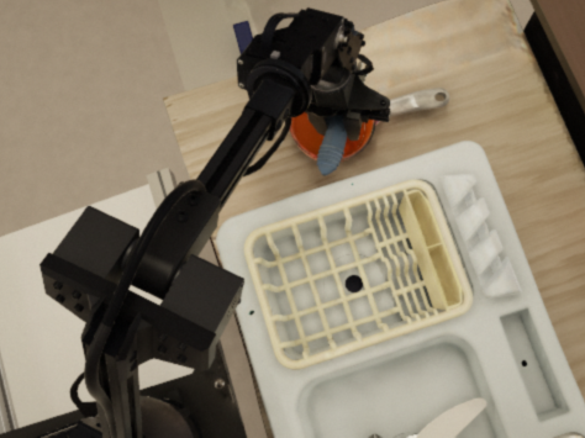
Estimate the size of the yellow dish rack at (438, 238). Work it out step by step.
Physical size ≈ 18.6 cm
Opposite edges: (260, 305), (452, 241)
Size in pixels = √((452 − 260)² + (305 − 241)²) = 202 px
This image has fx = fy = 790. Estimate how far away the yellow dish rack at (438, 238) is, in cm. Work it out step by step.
Depth = focal length × physical size ÷ size in pixels = 790 × 18.6 ÷ 202 = 72.7 cm
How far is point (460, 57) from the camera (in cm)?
86.7
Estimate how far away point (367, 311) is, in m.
0.773
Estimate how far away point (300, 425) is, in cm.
70.4
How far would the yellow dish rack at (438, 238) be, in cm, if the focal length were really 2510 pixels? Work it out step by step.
Depth = focal length × physical size ÷ size in pixels = 2510 × 18.6 ÷ 202 = 231.1 cm
